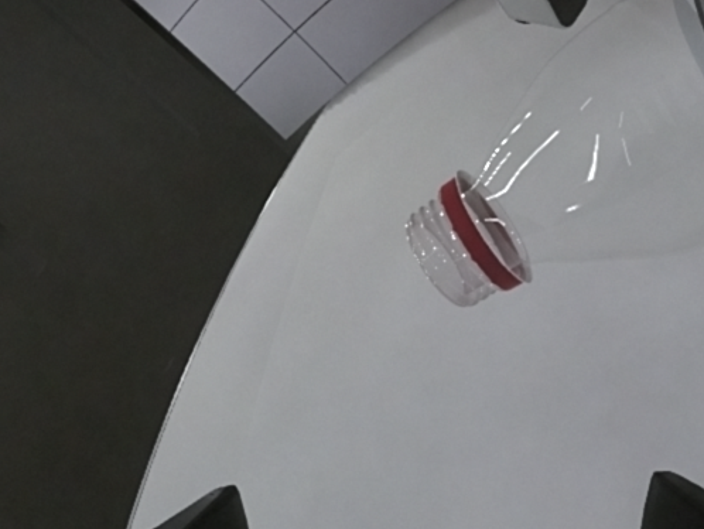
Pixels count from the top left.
Q: Which is the closer of the two, the surface at (385, 525) or the surface at (464, 219)?
A: The surface at (464, 219)
Q: Guess how far the surface at (406, 171) is from the lens.
A: 80 cm
Q: Depth estimate for the surface at (581, 318), please.
A: 30 cm
Q: From the camera, how far is the surface at (573, 446)?
A: 24 cm
Q: How far into the scene is the surface at (511, 362), counting from the camera?
A: 32 cm
Q: What's the range from the camera to the surface at (406, 461)?
A: 33 cm
